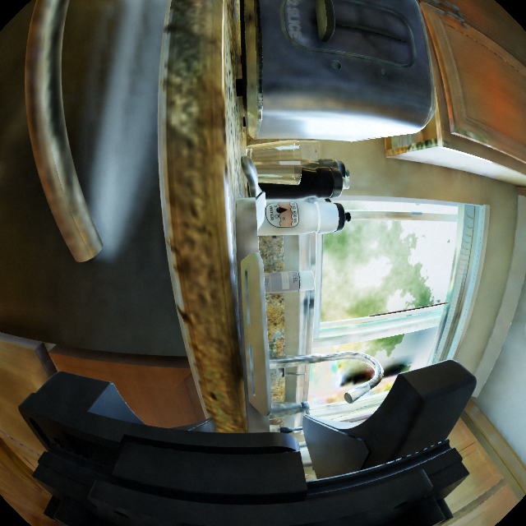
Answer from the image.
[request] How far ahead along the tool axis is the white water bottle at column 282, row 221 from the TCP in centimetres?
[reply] around 40.3 cm
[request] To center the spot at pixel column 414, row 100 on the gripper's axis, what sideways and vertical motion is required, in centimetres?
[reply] 14.5 cm right / 23.9 cm up
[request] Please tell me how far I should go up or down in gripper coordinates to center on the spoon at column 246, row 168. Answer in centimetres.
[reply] 16.9 cm up
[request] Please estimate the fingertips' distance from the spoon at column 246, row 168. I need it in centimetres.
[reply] around 21.3 cm
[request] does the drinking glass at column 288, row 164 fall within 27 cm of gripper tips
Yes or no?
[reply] no
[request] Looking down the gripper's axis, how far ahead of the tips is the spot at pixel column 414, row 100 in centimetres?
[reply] around 7.4 cm
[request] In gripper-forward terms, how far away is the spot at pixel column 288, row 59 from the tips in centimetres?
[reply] around 6.8 cm
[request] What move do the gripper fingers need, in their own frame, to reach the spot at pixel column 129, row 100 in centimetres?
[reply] 8.9 cm left / 21.2 cm up / 4.5 cm forward
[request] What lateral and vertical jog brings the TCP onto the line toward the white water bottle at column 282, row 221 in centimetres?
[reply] 6.0 cm right / 10.2 cm up
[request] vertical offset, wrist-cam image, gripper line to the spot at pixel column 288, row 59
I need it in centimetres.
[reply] 25.3 cm up
